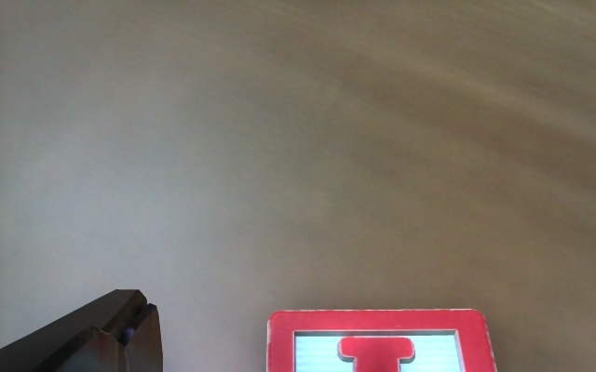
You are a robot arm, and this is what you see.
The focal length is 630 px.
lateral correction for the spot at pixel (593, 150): Right.
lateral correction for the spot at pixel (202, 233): Left.
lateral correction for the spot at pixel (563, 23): Right.
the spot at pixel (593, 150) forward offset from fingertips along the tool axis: 7 centimetres.
